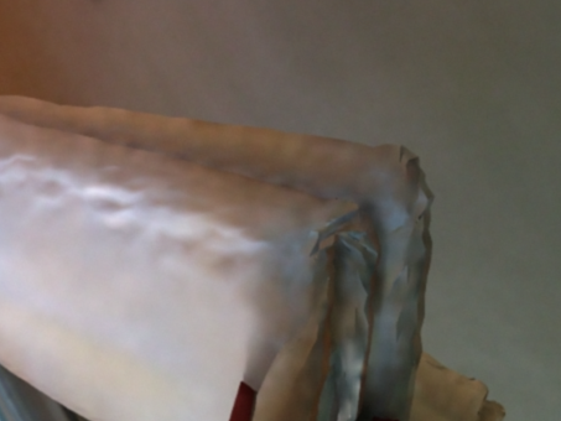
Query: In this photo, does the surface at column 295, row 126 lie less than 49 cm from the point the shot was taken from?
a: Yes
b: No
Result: a
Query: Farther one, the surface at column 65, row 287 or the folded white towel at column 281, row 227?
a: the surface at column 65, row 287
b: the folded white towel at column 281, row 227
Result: a
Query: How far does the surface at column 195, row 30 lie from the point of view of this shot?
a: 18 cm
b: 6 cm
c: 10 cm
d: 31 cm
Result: d
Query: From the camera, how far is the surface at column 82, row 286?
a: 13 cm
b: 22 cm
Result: a
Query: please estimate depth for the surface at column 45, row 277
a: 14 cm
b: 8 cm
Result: a
